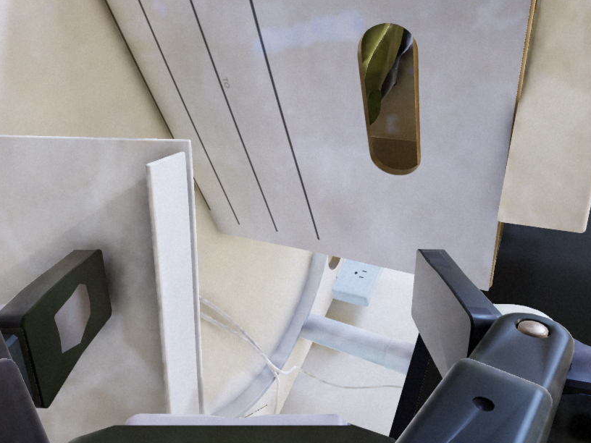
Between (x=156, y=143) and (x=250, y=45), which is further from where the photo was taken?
(x=250, y=45)

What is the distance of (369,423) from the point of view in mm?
630

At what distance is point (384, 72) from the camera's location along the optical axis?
0.340 m

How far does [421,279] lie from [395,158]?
1.239 ft

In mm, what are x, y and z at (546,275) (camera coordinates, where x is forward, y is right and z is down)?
(484, 283, 61)

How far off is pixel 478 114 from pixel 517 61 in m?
0.033

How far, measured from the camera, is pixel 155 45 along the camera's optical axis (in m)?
0.298

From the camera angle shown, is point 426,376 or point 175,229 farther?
point 426,376

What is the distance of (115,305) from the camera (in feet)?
0.405

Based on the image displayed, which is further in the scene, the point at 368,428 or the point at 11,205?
the point at 368,428

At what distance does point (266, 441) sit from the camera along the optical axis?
0.052 metres

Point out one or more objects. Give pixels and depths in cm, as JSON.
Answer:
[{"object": "white cable", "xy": [258, 351], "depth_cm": 50.0}]

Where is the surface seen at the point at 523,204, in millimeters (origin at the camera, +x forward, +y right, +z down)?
(224, 118, -9)

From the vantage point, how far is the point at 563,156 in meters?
0.215

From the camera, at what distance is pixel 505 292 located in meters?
0.485

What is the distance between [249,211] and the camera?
0.394 m

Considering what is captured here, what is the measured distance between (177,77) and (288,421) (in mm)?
298

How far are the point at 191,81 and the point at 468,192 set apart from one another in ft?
0.677
